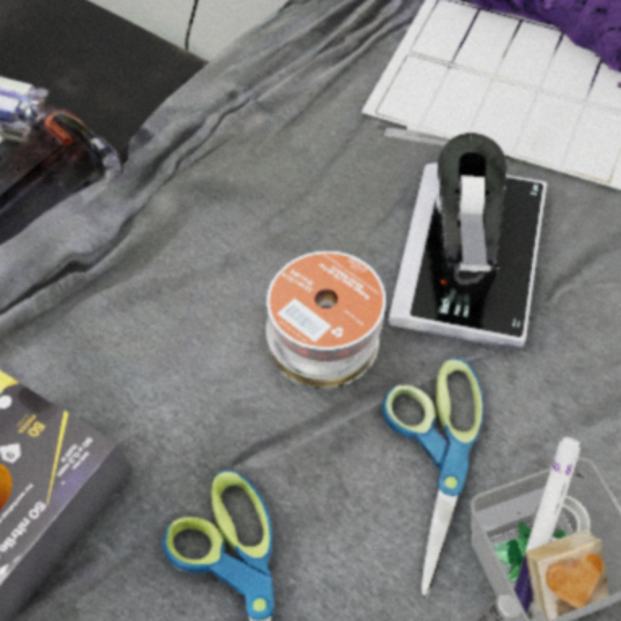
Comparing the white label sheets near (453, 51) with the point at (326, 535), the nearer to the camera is the point at (326, 535).
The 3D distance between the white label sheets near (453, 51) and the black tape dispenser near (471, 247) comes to 34 cm.
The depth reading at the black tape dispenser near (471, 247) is 79 cm.
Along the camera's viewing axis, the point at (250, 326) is 84 cm out.
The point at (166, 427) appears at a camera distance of 79 cm.
